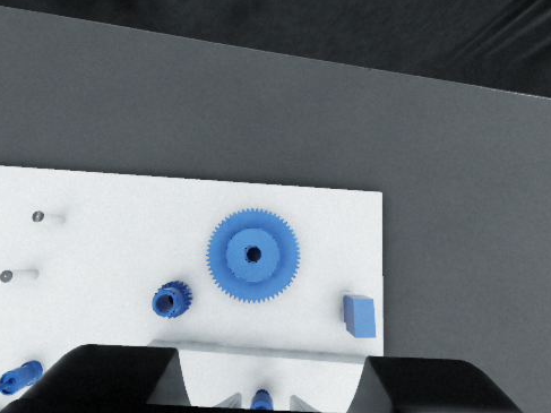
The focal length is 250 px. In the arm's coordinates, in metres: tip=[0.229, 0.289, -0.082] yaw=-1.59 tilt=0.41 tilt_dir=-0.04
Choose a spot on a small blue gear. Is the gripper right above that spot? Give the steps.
Small blue gear: at (178, 292)
Spot straight below the gripper: (265, 386)
Error right in the image ≈ -0.057 m
Error up in the image ≈ 0.052 m
Image right, in the arm's axes = (cos(yaw), sin(yaw)) = (cos(-1.59), sin(-1.59)) = (-0.019, -1.000)
Image up, in the arm's axes = (-sin(yaw), cos(yaw)) = (1.000, -0.019)
Move = error right × image right + error up × image up = -0.057 × (-0.019, -1.000) + 0.052 × (1.000, -0.019) = (0.053, 0.056) m
Target = tip + move = (0.229, 0.289) + (0.053, 0.056) = (0.282, 0.345) m
Distance to move = √(0.053² + 0.056²) = 0.077 m
Lined up (within 0.02 m)? 0.077 ≥ 0.02, so no
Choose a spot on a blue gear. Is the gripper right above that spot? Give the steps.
Blue gear: at (280, 264)
Spot straight below the gripper: (265, 386)
Error right in the image ≈ 0.007 m
Error up in the image ≈ 0.072 m
Image right, in the arm's axes = (cos(yaw), sin(yaw)) = (cos(-1.59), sin(-1.59)) = (-0.019, -1.000)
Image up, in the arm's axes = (-sin(yaw), cos(yaw)) = (1.000, -0.019)
Move = error right × image right + error up × image up = 0.007 × (-0.019, -1.000) + 0.072 × (1.000, -0.019) = (0.072, -0.008) m
Target = tip + move = (0.229, 0.289) + (0.072, -0.008) = (0.301, 0.281) m
Distance to move = √(0.072² + (-0.008)²) = 0.072 m
Lined up (within 0.02 m)? 0.072 ≥ 0.02, so no
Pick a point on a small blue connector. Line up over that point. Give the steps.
Small blue connector: at (34, 369)
Spot straight below the gripper: (265, 386)
Error right in the image ≈ -0.147 m
Error up in the image ≈ -0.001 m
Image right, in the arm's axes = (cos(yaw), sin(yaw)) = (cos(-1.59), sin(-1.59)) = (-0.019, -1.000)
Image up, in the arm's axes = (-sin(yaw), cos(yaw)) = (1.000, -0.019)
Move = error right × image right + error up × image up = -0.147 × (-0.019, -1.000) + (-0.001) × (1.000, -0.019) = (0.002, 0.147) m
Target = tip + move = (0.229, 0.289) + (0.002, 0.147) = (0.231, 0.436) m
Distance to move = √(0.002² + 0.147²) = 0.147 m
Already lined up (within 0.02 m)? 0.147 ≥ 0.02, so no
